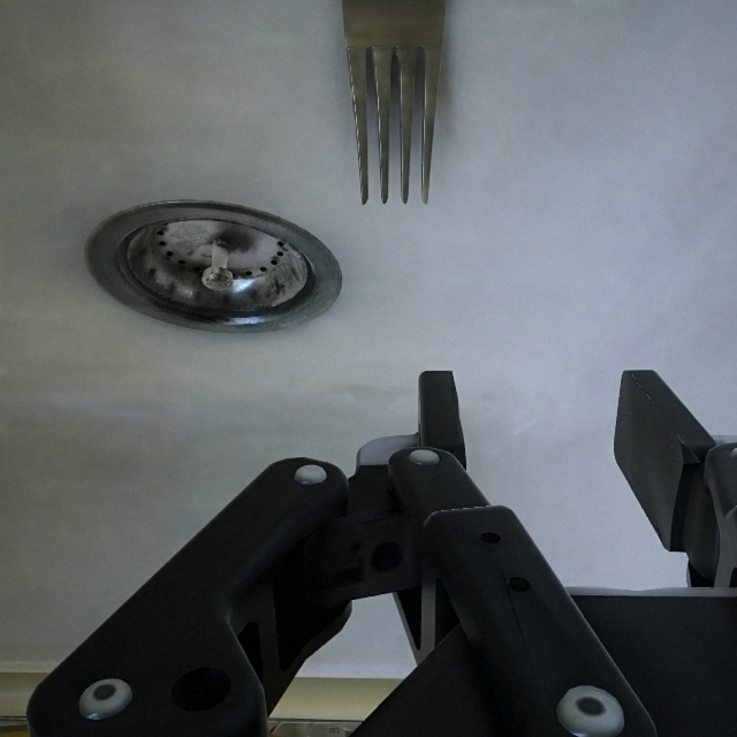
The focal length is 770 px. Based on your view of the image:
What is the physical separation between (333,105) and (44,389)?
0.282 meters

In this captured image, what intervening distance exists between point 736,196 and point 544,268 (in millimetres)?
84

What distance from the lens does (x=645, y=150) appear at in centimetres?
26.0

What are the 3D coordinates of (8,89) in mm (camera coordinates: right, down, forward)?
(-112, -87, 240)

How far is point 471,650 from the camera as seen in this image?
87mm

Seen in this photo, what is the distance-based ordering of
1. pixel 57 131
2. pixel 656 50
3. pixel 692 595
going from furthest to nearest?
pixel 57 131, pixel 656 50, pixel 692 595

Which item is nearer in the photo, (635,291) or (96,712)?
(96,712)

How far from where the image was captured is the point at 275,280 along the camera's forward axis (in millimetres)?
374

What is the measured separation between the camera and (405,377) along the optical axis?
1.443ft

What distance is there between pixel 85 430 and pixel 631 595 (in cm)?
40.3

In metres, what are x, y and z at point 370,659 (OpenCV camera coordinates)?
(0.001, 0.154, 0.407)

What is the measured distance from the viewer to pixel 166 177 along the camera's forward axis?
11.11 inches

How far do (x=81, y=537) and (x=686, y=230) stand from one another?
34.0 cm

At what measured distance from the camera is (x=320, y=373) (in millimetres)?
439

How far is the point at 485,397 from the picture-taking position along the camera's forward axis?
45.5 centimetres

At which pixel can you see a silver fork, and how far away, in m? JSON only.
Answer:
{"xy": [379, 29], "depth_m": 0.213}

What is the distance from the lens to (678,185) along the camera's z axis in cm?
27.6

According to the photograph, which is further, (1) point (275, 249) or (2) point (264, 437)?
(2) point (264, 437)
